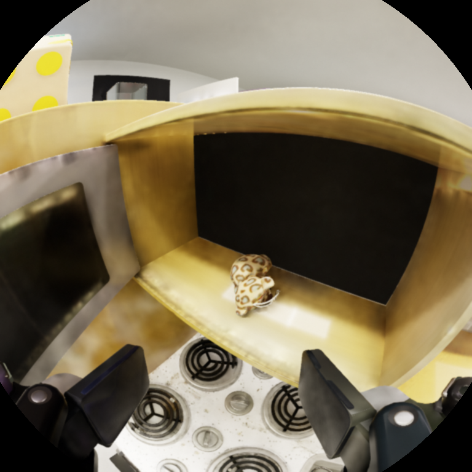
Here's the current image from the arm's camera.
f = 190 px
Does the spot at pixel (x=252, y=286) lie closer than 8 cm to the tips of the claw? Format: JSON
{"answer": false}
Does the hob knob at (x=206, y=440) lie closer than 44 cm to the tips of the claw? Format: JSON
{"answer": true}
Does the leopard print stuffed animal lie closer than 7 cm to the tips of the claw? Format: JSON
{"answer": false}
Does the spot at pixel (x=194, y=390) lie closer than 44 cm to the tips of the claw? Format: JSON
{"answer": true}
